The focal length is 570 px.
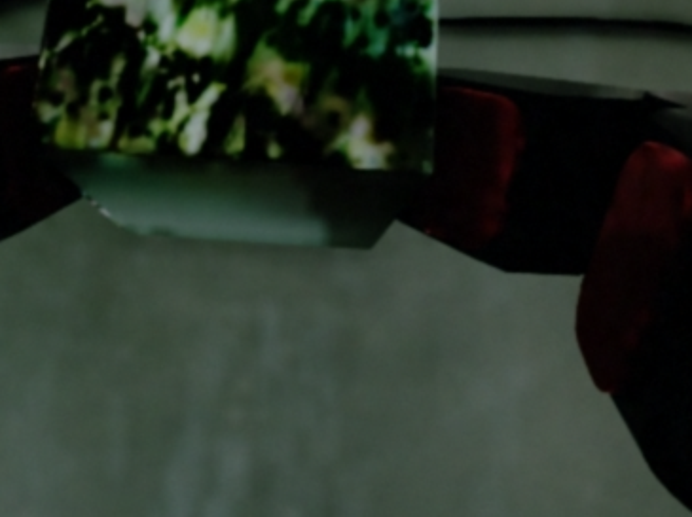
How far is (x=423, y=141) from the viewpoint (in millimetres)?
128

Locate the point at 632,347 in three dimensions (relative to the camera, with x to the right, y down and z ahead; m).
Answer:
(0.037, 0.012, 0.081)

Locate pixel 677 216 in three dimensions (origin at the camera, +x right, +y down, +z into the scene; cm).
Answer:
(3.9, -0.5, 7.5)

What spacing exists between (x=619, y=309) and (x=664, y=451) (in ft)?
0.065

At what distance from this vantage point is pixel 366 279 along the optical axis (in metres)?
0.253

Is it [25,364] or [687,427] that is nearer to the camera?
[687,427]

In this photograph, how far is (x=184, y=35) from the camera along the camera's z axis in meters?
0.127

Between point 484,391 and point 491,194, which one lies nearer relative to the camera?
point 491,194

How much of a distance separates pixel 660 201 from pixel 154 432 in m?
0.202

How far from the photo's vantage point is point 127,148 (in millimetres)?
120

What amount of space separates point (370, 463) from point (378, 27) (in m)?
0.174

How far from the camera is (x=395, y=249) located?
0.259m

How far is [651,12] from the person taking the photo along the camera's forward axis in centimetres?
30.9

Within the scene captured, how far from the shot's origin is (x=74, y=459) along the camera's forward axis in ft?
0.701

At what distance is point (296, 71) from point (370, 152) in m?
0.025

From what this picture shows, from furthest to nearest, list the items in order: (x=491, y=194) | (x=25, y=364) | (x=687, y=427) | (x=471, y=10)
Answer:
1. (x=471, y=10)
2. (x=25, y=364)
3. (x=491, y=194)
4. (x=687, y=427)

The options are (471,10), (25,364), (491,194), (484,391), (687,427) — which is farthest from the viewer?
(471,10)

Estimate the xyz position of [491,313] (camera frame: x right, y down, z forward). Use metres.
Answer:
(0.063, 0.025, 0.262)

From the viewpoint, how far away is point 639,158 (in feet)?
0.296

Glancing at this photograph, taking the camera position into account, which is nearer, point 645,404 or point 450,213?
point 645,404

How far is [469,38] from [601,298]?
0.222 metres

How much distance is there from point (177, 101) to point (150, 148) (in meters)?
0.012

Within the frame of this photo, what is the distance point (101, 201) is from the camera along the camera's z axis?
157mm
